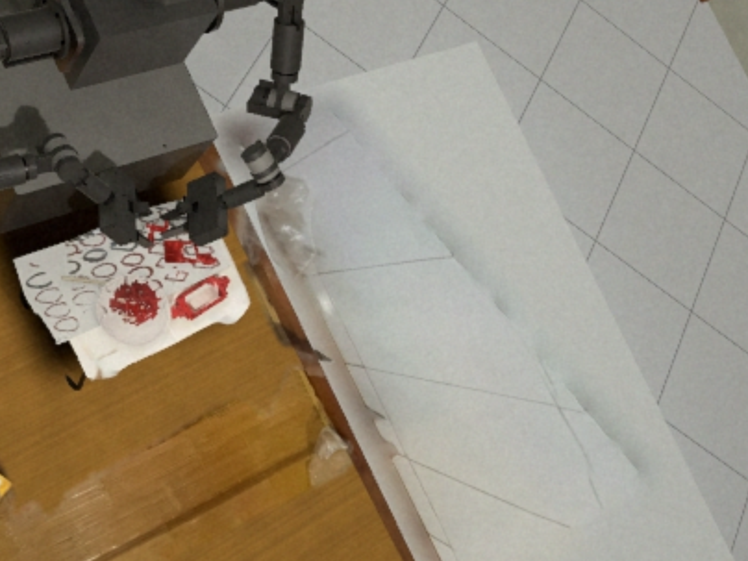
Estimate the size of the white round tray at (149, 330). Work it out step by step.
True size ≈ 17.5 cm
Opposite edges: (96, 311), (170, 311)
Size in pixels = 170 − 96 = 74 px
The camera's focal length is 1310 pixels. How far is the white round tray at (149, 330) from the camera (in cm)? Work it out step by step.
Depth = focal length × true size / size in pixels = 1310 × 17.5 / 74 = 309.8 cm
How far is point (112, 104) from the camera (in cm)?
318.1
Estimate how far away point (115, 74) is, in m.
2.925
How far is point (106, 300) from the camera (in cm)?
307.8
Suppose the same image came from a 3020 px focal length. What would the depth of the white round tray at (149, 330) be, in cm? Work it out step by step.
Depth = focal length × true size / size in pixels = 3020 × 17.5 / 74 = 714.2 cm
